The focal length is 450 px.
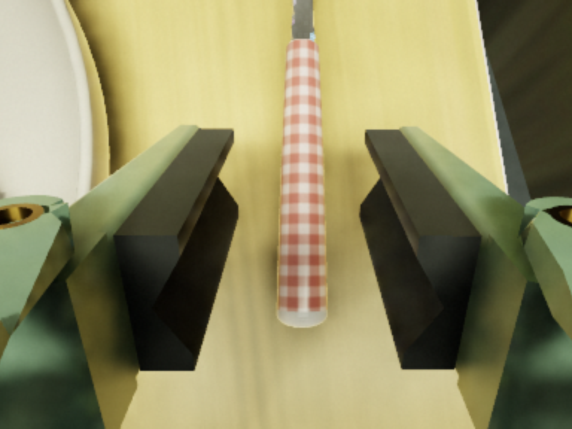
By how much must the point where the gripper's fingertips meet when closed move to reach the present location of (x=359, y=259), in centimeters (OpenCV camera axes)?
(2.1, 2.4, 4.5)

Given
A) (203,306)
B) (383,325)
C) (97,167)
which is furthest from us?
(383,325)

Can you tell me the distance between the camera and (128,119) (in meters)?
0.15

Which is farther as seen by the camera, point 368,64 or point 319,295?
point 368,64

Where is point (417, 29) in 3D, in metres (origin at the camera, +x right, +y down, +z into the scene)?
(0.046, -0.065, 0.154)

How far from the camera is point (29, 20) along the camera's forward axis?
149mm

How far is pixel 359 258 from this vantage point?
14.6 cm

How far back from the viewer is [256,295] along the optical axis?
0.15 m

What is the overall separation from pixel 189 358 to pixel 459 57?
0.454 ft

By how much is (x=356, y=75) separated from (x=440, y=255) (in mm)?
113

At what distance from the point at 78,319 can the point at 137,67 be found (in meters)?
0.13

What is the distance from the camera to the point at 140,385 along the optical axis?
5.67 inches

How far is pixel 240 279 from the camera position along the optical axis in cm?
14.7

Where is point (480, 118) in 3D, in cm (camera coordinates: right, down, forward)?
(6.7, -3.3, 15.0)

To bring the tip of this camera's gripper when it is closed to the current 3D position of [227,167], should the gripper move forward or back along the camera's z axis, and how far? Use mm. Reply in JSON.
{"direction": "forward", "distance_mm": 50}

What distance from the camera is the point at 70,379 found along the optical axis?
0.155 ft

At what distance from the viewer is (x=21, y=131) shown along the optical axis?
0.15m

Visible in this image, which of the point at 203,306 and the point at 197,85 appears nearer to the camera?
the point at 203,306

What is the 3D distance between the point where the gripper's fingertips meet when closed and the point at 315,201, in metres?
0.03

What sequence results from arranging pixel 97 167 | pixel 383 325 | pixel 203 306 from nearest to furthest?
1. pixel 203 306
2. pixel 97 167
3. pixel 383 325

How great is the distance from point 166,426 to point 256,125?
0.10m

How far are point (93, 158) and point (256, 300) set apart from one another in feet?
0.21

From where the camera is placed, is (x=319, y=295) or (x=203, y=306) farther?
(x=319, y=295)

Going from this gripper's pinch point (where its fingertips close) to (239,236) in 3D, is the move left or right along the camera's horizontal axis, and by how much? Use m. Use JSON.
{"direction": "left", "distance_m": 0.019}

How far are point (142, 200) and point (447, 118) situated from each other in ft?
0.39

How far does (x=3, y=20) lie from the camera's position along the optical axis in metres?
0.15

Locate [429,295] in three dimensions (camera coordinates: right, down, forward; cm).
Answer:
(2.0, 1.1, 6.1)
